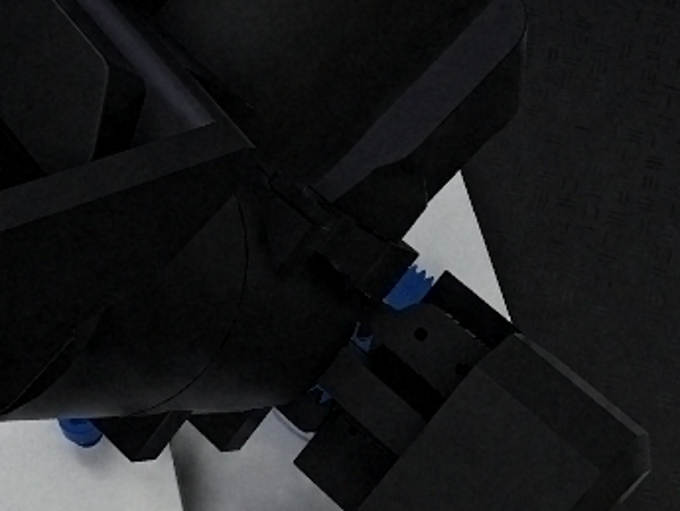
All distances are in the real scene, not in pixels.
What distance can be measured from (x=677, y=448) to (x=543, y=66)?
14.6 centimetres

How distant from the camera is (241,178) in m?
0.162

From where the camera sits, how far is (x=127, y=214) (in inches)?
5.91

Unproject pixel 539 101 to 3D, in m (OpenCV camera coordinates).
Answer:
(0.068, -0.053, 0.461)

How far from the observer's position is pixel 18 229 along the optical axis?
0.138 meters

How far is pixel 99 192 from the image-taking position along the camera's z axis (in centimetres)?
14.4

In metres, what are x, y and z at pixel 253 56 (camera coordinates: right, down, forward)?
(-0.012, -0.027, 0.177)

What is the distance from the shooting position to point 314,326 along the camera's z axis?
0.265m

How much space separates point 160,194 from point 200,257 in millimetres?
60

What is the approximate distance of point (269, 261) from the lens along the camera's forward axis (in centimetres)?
23.9

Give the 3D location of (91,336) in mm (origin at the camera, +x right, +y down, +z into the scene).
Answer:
(-36, 12, 186)

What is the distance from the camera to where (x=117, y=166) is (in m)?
0.148

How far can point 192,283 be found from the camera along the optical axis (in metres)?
0.209

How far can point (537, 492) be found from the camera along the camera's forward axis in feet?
0.865
